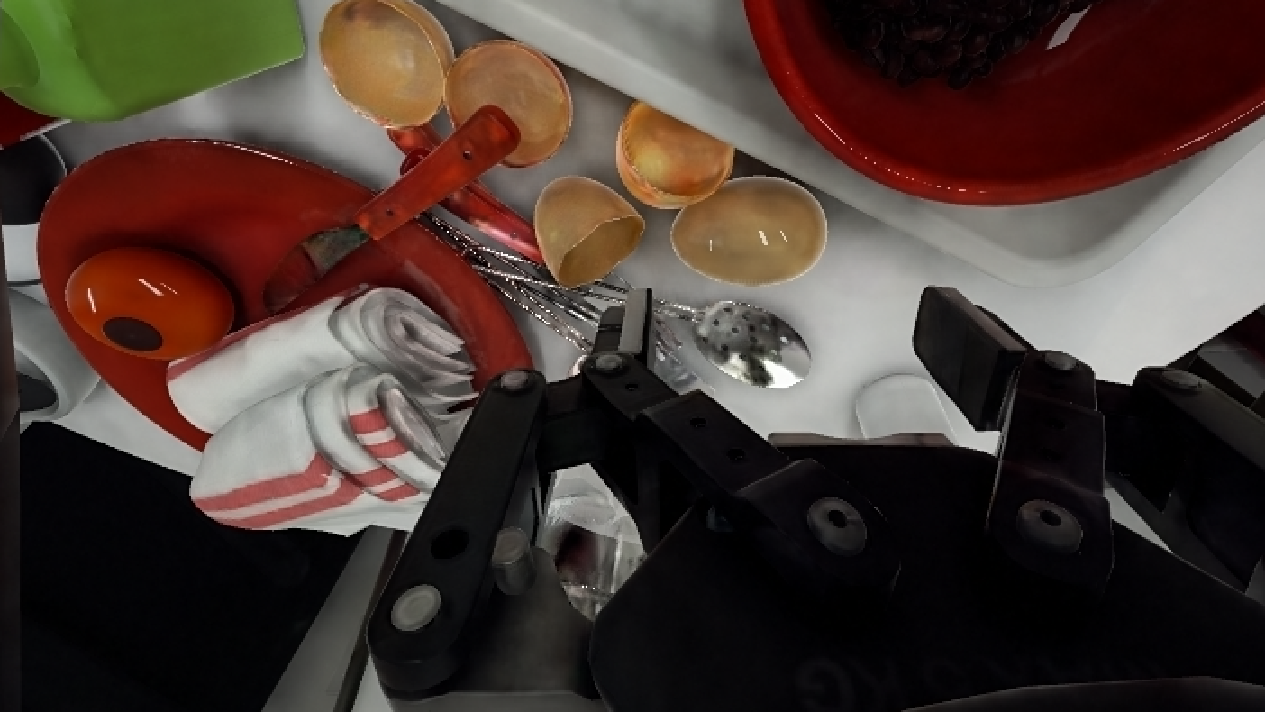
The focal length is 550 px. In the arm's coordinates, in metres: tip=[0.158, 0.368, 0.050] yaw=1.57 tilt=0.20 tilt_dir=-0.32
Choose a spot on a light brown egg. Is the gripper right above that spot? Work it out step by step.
Light brown egg: pixel (741, 219)
Spot straight below the gripper: (766, 232)
Gap right in the image ≈ -0.010 m
Gap up in the image ≈ 0.003 m
Image right, in the arm's axes = (cos(yaw), sin(yaw)) = (cos(1.57), sin(1.57)) = (0.001, 1.000)
Image up, in the arm's axes = (-sin(yaw), cos(yaw)) = (-1.000, 0.001)
Move = gap right × image right + gap up × image up = -0.010 × (0.001, 1.000) + 0.003 × (-1.000, 0.001) = (-0.003, -0.010) m
Target = tip + move = (0.158, 0.368) + (-0.003, -0.010) = (0.155, 0.358) m
Length of the move = √((-0.003)² + (-0.010)²) = 0.010 m
Lined up (within 0.02 m)? 0.010 < 0.02, so yes
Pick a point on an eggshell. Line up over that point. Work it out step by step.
Eggshell: pixel (415, 58)
Spot straight below the gripper: (766, 232)
Gap right in the image ≈ -0.139 m
Gap up in the image ≈ 0.051 m
Image right, in the arm's axes = (cos(yaw), sin(yaw)) = (cos(1.57), sin(1.57)) = (0.001, 1.000)
Image up, in the arm's axes = (-sin(yaw), cos(yaw)) = (-1.000, 0.001)
Move = gap right × image right + gap up × image up = -0.139 × (0.001, 1.000) + 0.051 × (-1.000, 0.001) = (-0.051, -0.139) m
Target = tip + move = (0.158, 0.368) + (-0.051, -0.139) = (0.107, 0.229) m
Length of the move = √((-0.051)² + (-0.139)²) = 0.148 m
Lined up before the move (within 0.02 m)? 0.148 ≥ 0.02, so no
